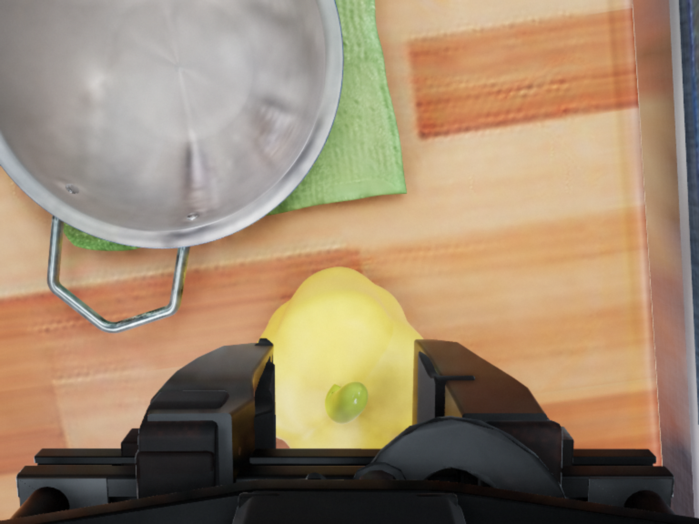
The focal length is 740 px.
Estimate depth: point <602, 32>. Use meters. Answer in JSON. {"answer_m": 0.220}
Estimate depth: point <527, 209>. Use meters. Answer in JSON. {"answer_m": 0.230}
Estimate depth: point <100, 489>. Use meters. Answer in JSON. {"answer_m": 0.111}
